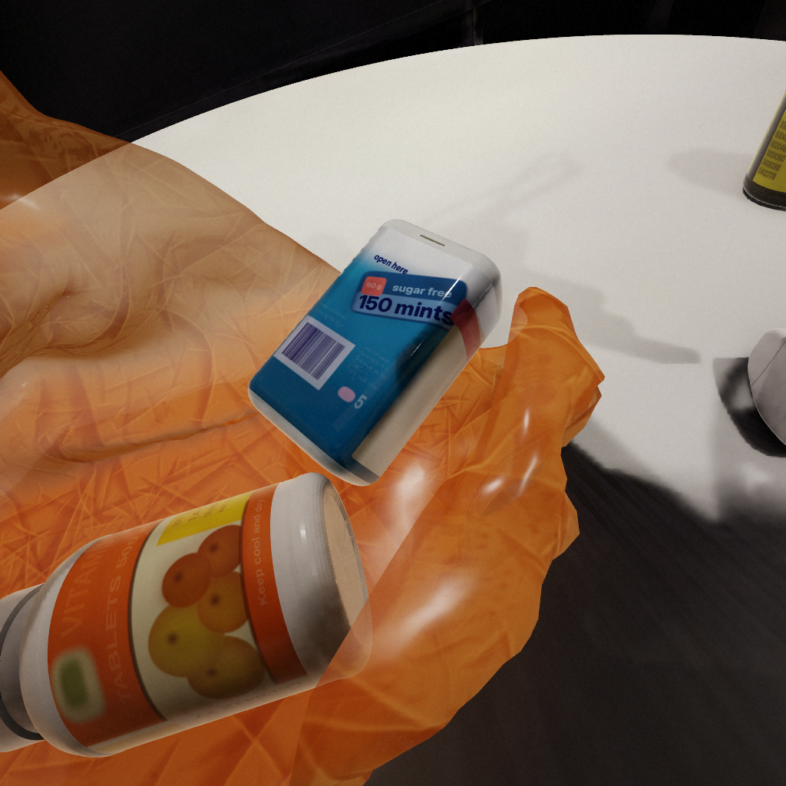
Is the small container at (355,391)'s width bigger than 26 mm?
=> yep
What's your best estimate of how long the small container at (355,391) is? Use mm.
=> 91
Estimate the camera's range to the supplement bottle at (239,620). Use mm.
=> 92
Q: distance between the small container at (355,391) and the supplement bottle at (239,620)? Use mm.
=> 72
